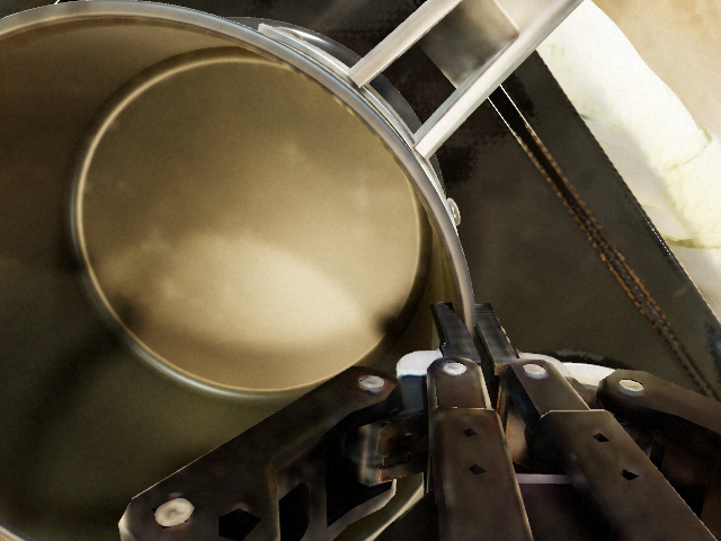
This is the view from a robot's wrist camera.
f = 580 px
depth at point (141, 348): 0.282 m.
point (340, 159) camera depth: 0.247 m.
3D distance between point (340, 159) and point (332, 502): 0.160 m.
depth at point (587, 374): 0.298 m.
point (261, 35) distance from viewpoint: 0.131 m.
camera-to-point (604, 106) distance: 0.331 m.
point (332, 502) depth from viewpoint: 0.118 m.
